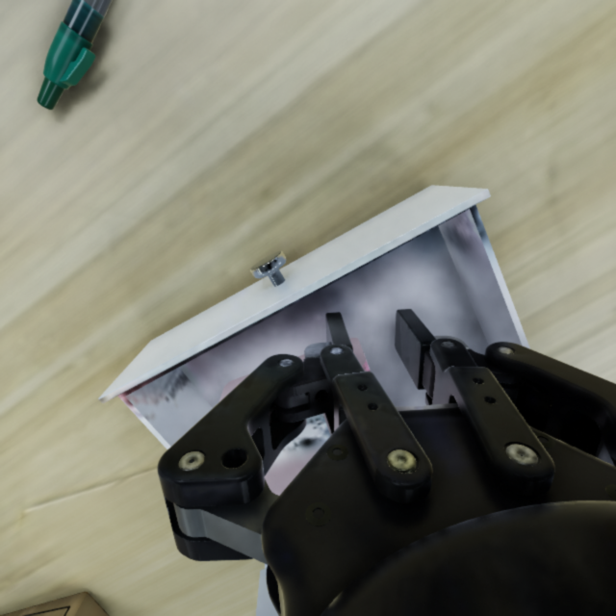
### how much deeper in the frame is the spot at pixel [537, 229] than the green pen at [74, 42]
Approximately 4.1cm

### how much deeper in the frame is the spot at pixel [36, 570] than the spot at pixel [414, 519]
Approximately 18.6cm

### how much deeper in the frame is the spot at pixel [282, 468] than the spot at pixel [440, 467]
Approximately 9.8cm

### Is the spot at pixel [101, 64] at less than 6cm from the camera? (Y/N)
N

